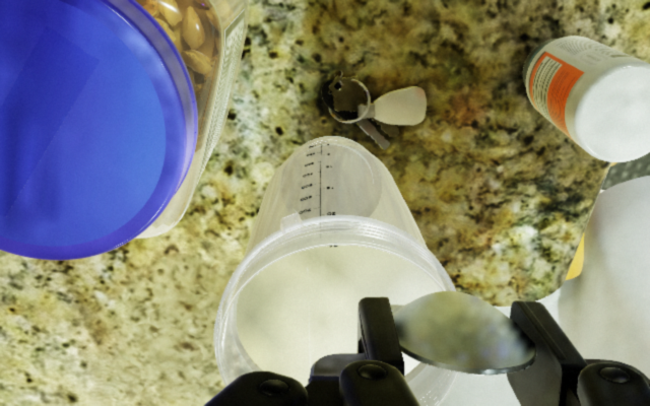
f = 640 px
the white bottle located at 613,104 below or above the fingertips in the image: Above
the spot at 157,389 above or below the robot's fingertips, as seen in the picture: Below
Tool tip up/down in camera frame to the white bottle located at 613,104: Up
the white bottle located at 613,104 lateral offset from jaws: Right: 105 millimeters
